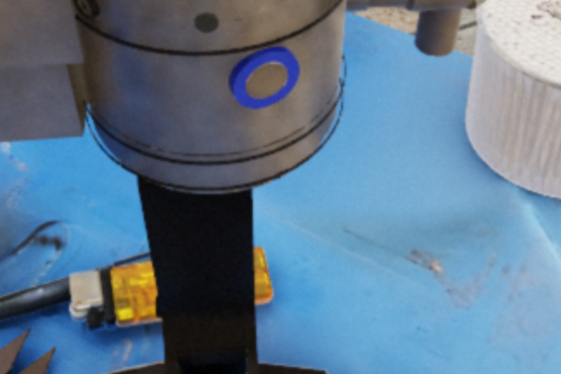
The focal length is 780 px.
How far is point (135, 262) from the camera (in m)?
0.33
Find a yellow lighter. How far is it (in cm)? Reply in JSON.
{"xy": [104, 291], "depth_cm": 31.4}
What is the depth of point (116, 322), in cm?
31.5
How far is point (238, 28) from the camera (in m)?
0.13
